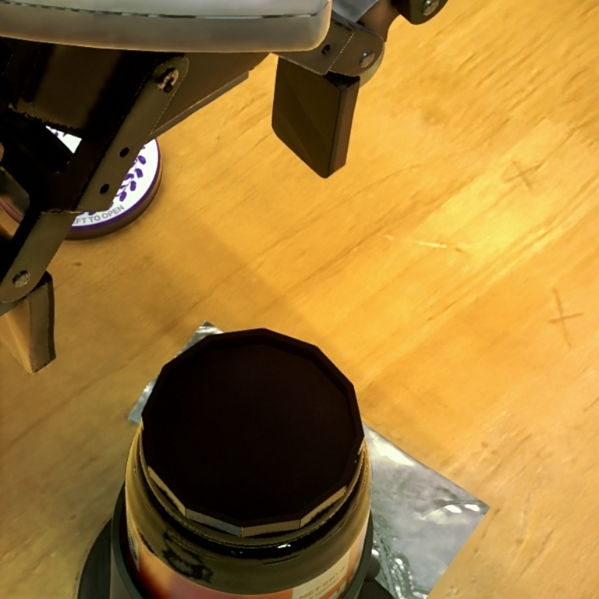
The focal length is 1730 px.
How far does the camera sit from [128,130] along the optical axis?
1.143 feet

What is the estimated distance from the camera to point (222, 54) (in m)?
0.363

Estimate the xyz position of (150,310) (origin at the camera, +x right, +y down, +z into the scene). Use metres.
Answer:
(-0.055, 0.004, 0.638)

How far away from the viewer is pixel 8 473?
60.1 cm

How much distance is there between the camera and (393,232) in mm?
661

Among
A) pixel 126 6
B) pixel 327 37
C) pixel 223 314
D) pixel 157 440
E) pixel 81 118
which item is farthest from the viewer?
pixel 223 314

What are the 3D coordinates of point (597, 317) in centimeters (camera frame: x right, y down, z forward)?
(11.1, 0.7, 64.6)

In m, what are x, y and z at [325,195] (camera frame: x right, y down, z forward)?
(0.010, -0.040, 0.668)

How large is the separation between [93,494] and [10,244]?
0.250 metres

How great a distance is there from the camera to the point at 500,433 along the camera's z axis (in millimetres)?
619

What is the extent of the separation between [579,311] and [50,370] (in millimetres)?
197

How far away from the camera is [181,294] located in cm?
64.2

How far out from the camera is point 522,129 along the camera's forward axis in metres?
0.689

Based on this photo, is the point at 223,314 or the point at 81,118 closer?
the point at 81,118

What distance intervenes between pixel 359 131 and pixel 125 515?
0.701 feet

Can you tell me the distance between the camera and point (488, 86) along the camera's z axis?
2.292ft

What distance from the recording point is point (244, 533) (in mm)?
454

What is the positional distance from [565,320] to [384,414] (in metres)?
0.080

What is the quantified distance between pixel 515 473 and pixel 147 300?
0.149 m

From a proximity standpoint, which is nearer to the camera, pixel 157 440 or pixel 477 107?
pixel 157 440

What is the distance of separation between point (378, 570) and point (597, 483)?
87 millimetres

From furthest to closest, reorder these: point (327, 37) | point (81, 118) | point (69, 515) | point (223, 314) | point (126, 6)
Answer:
point (223, 314), point (69, 515), point (327, 37), point (81, 118), point (126, 6)

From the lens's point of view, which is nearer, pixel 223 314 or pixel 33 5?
pixel 33 5
